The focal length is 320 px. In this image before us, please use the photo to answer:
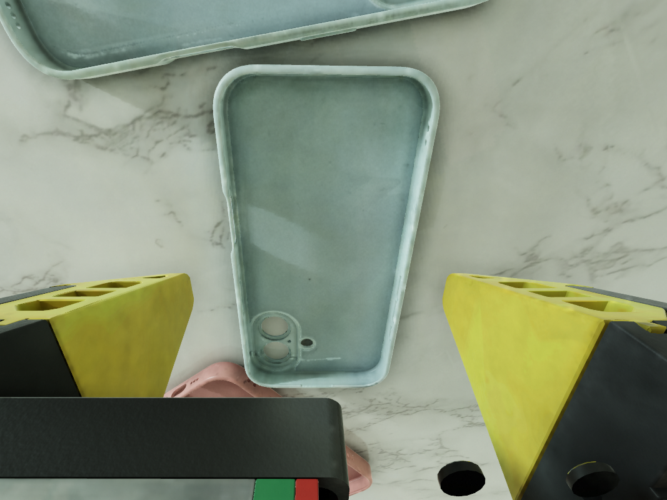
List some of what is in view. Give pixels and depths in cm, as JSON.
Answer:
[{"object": "light blue phone case", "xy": [345, 219], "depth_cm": 13.4}]

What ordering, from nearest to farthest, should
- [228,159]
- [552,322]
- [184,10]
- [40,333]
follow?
[40,333]
[552,322]
[184,10]
[228,159]

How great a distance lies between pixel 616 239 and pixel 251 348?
0.18m

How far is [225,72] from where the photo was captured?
0.11 meters

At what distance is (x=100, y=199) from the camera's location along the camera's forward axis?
12.5 cm

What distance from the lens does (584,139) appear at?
0.419 ft

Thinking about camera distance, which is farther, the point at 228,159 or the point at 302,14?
the point at 228,159

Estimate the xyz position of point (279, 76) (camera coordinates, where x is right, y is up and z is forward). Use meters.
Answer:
(-0.018, 0.058, 0.106)

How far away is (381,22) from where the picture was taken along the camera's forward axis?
0.309 feet

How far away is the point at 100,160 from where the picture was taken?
0.385 feet

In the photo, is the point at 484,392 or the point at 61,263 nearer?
the point at 484,392

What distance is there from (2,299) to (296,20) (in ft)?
0.35

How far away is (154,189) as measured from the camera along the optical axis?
0.408ft

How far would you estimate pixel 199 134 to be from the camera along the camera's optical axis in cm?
11.6

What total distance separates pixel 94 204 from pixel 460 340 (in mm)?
150

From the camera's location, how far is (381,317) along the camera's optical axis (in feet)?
0.53

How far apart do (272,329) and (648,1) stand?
0.607 feet

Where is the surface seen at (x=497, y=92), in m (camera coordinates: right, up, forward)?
(0.057, 0.055, 0.117)
